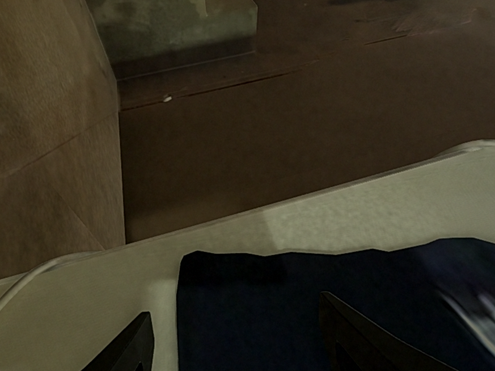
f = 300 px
Operator: How far should the hand move laterally to line up with point (379, 284)?
Robot: Close to 0.071 m right.
Operator: Which is closer to the hand's fingertips, point (356, 302) or point (184, 307)?
Robot: Point (184, 307) is nearer.
Operator: How far must I push the gripper forward so the fingertips line up with point (379, 284)?
Robot: 0.035 m from the fingertips.
